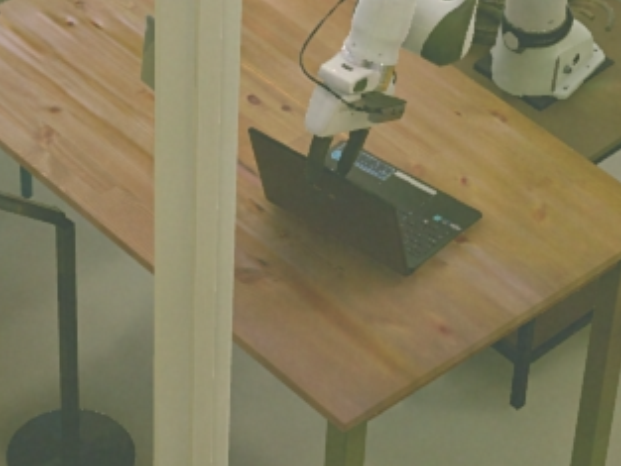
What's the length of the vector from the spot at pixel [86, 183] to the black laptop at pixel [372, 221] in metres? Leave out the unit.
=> 0.53
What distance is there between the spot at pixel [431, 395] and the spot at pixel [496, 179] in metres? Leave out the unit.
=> 0.77
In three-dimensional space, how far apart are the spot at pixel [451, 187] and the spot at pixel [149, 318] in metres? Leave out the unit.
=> 1.00
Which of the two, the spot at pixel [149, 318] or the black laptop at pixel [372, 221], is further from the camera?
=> spot at pixel [149, 318]
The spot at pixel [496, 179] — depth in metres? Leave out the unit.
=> 4.47
